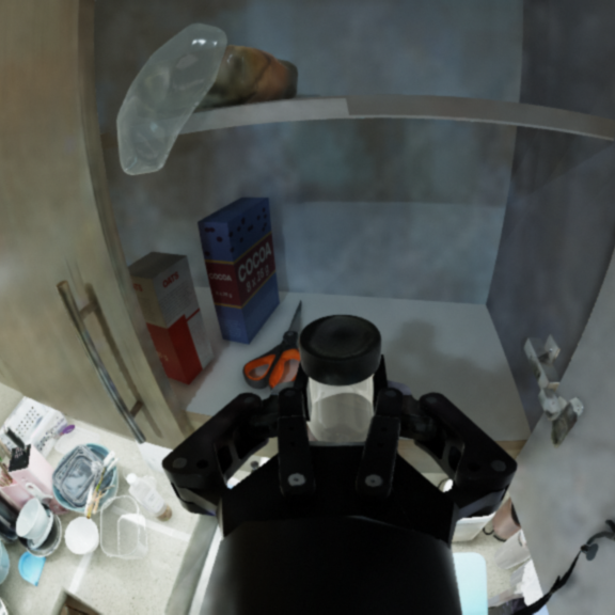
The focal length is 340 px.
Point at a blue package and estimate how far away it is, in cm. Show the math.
Position in the image: (247, 239)
Opposite edges: (232, 202), (247, 343)
Size in pixels = √((247 - 232)² + (343 - 202)²) = 142 px
True size ≈ 18.8 cm
Depth = focal length × true size / size in pixels = 340 × 18.8 / 142 = 45.0 cm
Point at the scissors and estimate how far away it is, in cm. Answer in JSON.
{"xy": [290, 344], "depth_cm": 43.8}
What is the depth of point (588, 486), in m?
0.202
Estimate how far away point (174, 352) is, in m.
0.355
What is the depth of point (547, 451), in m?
0.269
